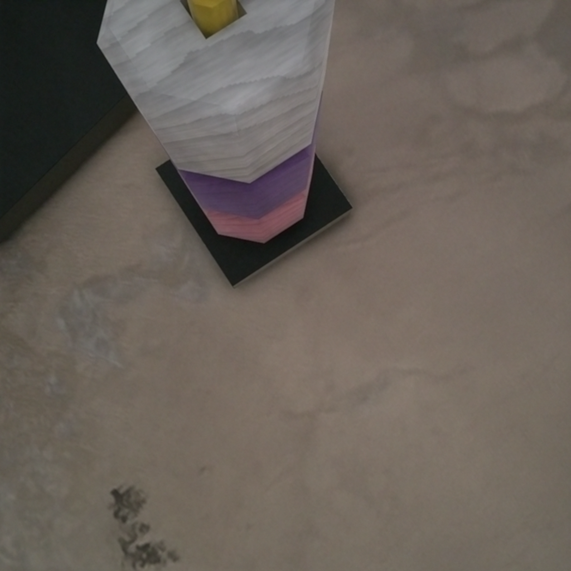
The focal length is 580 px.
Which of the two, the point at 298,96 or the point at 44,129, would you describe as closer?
the point at 298,96

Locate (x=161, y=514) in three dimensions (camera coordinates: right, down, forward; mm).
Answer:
(-42, 78, 199)

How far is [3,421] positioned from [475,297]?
0.562ft

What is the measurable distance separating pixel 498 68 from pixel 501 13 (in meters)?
0.02

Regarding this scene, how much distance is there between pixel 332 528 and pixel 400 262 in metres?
0.10

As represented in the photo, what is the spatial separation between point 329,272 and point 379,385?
43 mm

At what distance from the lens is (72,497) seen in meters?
0.20

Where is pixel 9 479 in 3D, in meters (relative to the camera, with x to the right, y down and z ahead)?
(-0.095, 0.067, 0.201)

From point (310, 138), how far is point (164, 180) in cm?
9.4

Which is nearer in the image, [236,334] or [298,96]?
[298,96]

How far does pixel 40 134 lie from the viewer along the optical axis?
198 millimetres

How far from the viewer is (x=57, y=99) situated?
199mm

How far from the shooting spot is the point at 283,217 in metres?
0.18

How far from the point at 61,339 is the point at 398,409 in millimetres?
121

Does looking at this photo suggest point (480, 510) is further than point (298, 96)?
Yes

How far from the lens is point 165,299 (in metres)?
0.21

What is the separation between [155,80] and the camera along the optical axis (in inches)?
3.68

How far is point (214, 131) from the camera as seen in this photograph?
9.7 centimetres

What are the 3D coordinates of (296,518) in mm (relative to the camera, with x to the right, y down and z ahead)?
(4, 80, 199)

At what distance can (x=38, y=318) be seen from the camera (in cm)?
20.6

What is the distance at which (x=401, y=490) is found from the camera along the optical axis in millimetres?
200
